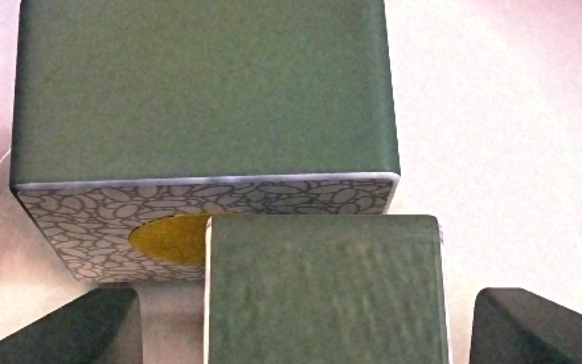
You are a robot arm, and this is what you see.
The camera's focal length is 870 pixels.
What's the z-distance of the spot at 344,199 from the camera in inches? 3.3
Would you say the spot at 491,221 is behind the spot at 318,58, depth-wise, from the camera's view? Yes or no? yes
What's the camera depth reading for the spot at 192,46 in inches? 3.2
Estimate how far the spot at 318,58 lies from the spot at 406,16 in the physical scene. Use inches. 1.7
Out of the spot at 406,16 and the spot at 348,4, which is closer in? spot at 348,4
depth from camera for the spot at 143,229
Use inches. 3.5
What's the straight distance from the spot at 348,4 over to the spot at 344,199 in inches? 0.7
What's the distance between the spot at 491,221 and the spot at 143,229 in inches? 1.9
